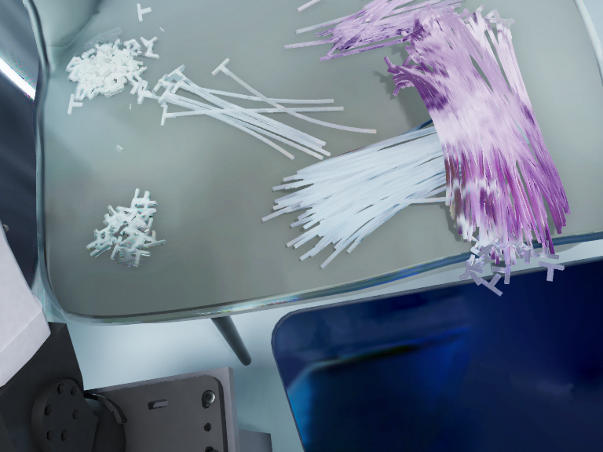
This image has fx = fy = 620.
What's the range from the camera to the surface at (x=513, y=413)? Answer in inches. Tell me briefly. Roughly 19.1 inches.
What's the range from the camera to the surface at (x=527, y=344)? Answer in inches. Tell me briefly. Roughly 19.8 inches.
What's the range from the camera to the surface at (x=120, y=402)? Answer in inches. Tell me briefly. Roughly 17.2 inches.
